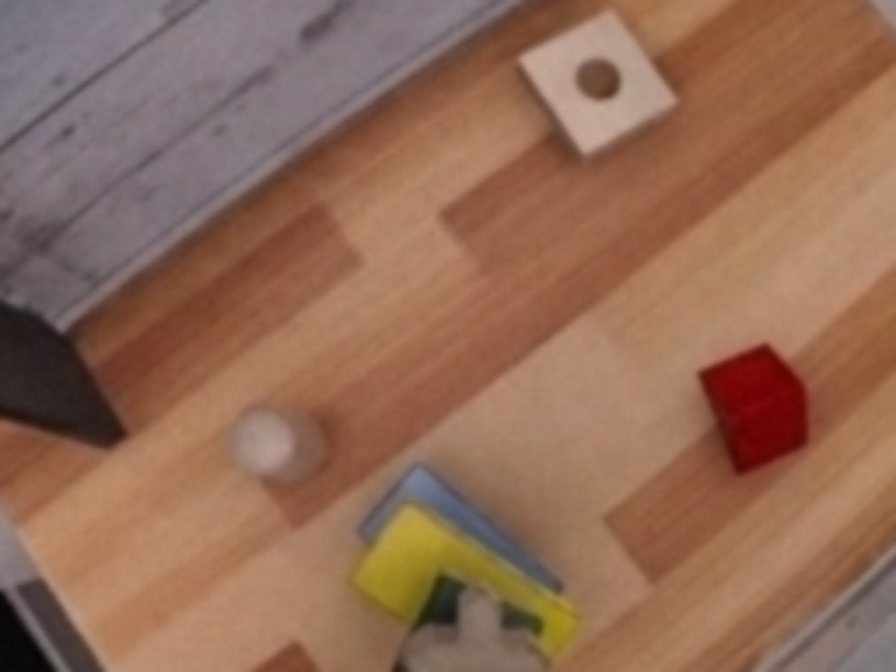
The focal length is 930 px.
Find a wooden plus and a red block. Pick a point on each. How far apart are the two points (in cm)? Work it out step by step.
Wooden plus: pixel (453, 656), depth ≈ 19.0 cm
Red block: pixel (754, 397), depth ≈ 30.0 cm
Difference across the image ≈ 10.9 cm
Depth difference = 30.0 - 19.0 = 11.0 cm
Straight-line distance = √(difference across the image² + depth difference²) = √(10.9² + 11.0²) = 15.5 cm
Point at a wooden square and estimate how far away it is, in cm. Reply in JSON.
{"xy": [579, 131], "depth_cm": 32.3}
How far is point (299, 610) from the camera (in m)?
0.301
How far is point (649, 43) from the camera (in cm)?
34.3
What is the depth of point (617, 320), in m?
0.322
